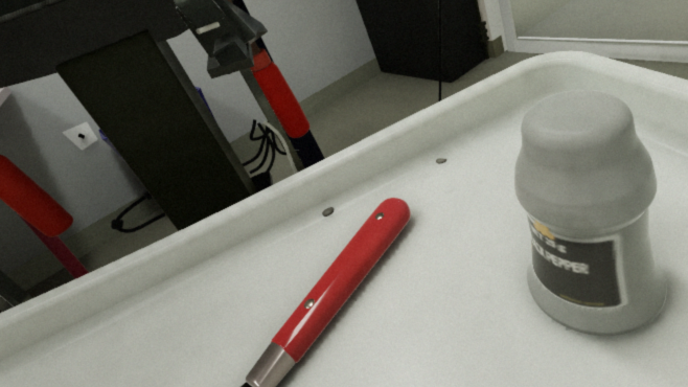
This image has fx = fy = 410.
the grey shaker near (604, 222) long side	3 in
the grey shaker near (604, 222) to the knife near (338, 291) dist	4 in
